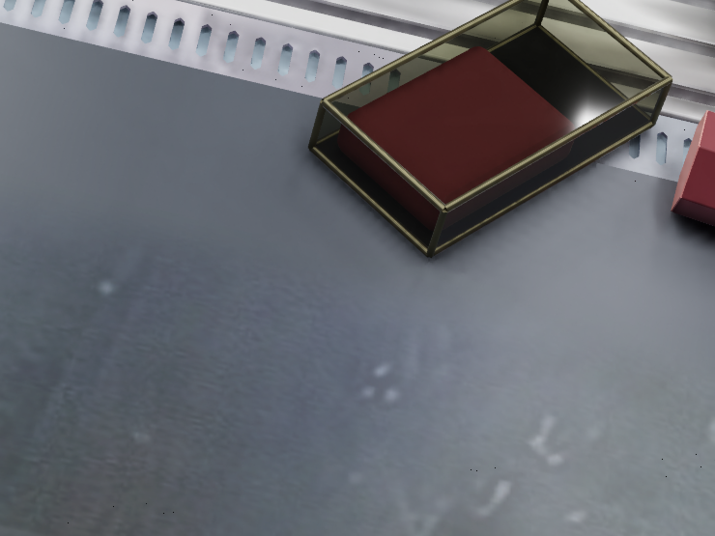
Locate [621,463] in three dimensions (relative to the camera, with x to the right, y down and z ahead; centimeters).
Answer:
(9.4, 7.0, 97.6)

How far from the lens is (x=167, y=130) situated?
104.2 cm

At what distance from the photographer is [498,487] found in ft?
3.141

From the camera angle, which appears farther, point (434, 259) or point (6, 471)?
point (434, 259)

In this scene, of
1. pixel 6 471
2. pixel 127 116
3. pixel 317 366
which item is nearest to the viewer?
pixel 6 471

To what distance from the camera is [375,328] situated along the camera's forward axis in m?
0.996

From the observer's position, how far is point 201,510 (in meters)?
0.924

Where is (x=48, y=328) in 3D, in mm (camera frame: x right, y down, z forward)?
(-109, 21, 964)

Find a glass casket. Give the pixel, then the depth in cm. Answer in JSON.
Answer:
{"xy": [532, 114], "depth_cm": 105.0}

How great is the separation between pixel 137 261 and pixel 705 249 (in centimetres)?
22.4

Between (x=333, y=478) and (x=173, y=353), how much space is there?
0.074m

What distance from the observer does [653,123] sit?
1.096 m

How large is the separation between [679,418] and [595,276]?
0.071 metres

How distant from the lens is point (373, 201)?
40.71 inches

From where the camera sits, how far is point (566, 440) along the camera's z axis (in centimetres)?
97.8

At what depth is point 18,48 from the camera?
1.055m

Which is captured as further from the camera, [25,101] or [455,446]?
[25,101]

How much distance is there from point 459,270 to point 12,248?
0.548 feet
